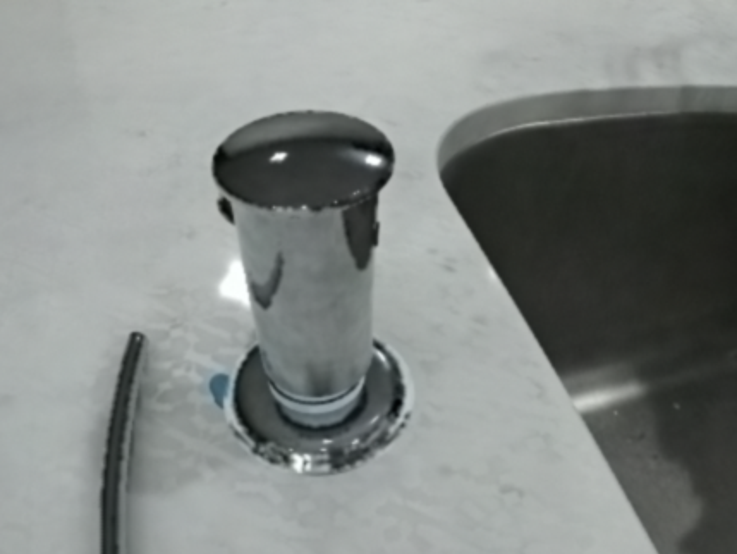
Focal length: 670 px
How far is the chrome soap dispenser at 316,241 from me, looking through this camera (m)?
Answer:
0.130 meters
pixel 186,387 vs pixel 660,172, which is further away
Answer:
Pixel 660,172
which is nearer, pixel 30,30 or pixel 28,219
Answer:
Pixel 28,219
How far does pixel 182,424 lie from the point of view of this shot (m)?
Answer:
0.180 meters
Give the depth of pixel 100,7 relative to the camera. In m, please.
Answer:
0.461 meters
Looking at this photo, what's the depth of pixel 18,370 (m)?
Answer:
0.194 meters
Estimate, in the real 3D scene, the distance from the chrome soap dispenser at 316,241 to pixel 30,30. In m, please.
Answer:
0.430 meters
